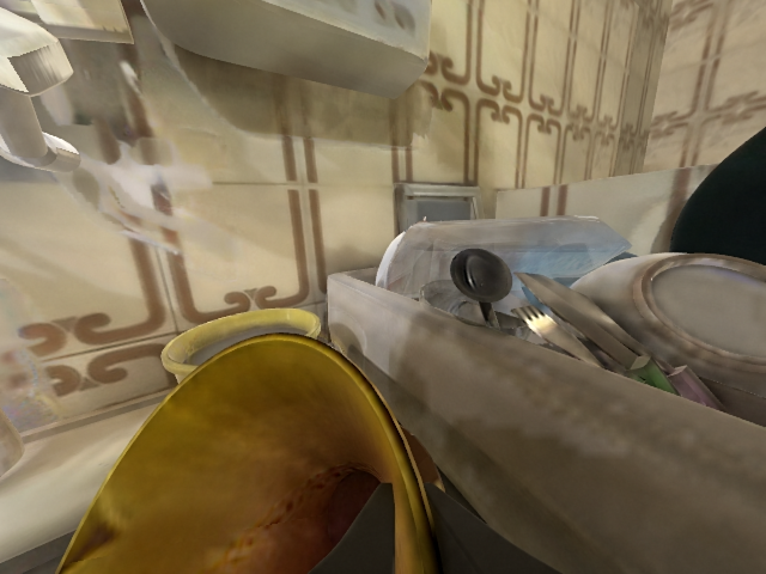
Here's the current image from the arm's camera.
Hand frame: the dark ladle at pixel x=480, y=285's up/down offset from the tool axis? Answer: 6.0 cm up
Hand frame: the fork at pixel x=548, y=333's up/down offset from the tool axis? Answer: 3.4 cm up
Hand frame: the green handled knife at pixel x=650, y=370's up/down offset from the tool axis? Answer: 2.2 cm up
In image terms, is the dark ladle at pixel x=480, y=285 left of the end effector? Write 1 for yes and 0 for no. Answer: 0
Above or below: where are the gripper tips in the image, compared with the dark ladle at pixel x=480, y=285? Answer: below
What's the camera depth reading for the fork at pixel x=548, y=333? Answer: 13.6 cm
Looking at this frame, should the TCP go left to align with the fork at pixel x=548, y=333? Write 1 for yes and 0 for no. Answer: 0
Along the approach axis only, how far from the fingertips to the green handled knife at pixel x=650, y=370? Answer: 4.5 cm
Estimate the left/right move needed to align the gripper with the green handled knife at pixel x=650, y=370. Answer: 10.5 cm right
